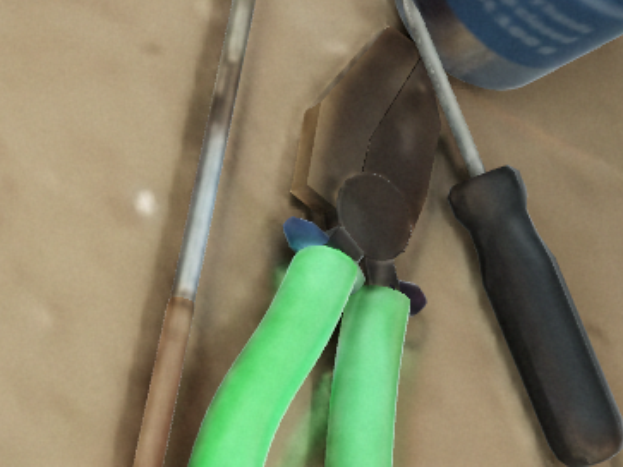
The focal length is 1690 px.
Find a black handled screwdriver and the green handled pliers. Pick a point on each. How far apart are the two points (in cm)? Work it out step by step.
Black handled screwdriver: pixel (519, 266), depth ≈ 49.0 cm
Green handled pliers: pixel (354, 213), depth ≈ 47.4 cm
Difference in the image plane ≈ 5.3 cm
Depth difference = 49.0 − 47.4 = 1.6 cm
Distance = √(difference in the image plane² + depth difference²) = √(5.3² + 1.6²) = 5.5 cm
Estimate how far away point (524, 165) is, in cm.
53.0
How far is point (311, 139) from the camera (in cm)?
47.9
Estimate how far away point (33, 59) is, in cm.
46.0
